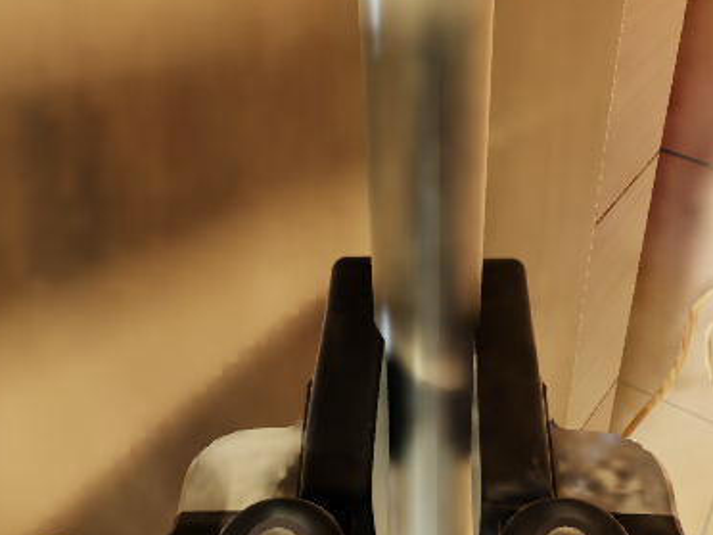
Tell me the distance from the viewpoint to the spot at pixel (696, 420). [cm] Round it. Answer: 118 centimeters
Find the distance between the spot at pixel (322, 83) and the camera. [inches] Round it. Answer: 5 inches
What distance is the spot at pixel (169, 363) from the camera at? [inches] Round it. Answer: 4 inches
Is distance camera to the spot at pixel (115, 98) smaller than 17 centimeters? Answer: yes
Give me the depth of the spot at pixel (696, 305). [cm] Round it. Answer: 100 centimeters
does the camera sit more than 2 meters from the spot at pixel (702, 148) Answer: no
